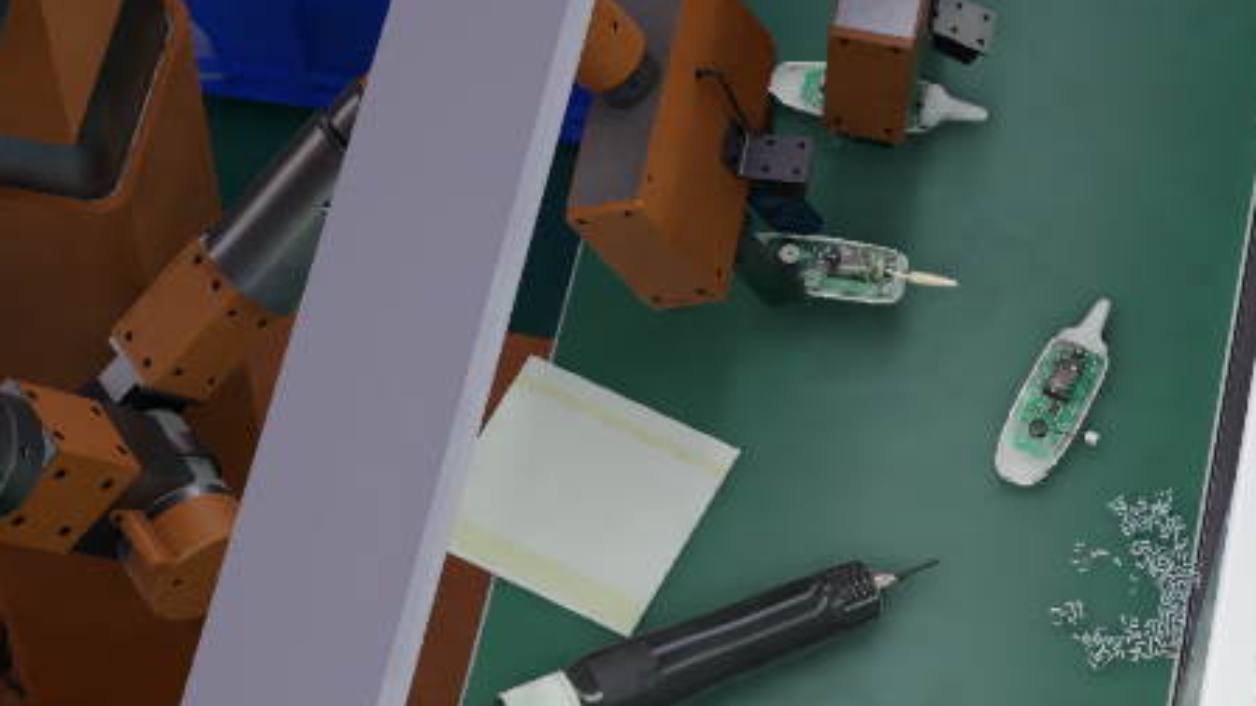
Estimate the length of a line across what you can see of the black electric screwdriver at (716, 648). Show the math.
Real size ≈ 3.6 cm
Edge pixels: (702, 614), (729, 680)
Size in the image = √((729 − 702)² + (680 − 614)²) = 71 px
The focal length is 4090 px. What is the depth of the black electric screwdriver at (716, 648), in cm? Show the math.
Distance from the camera = focal length × real size ÷ size in the image = 4090 × 3.6 ÷ 71 = 207.4 cm
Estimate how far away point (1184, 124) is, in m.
2.235
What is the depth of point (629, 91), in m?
2.014
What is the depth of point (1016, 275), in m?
2.189
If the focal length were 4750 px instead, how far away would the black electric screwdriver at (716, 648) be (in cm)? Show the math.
Distance from the camera = focal length × real size ÷ size in the image = 4750 × 3.6 ÷ 71 = 240.8 cm
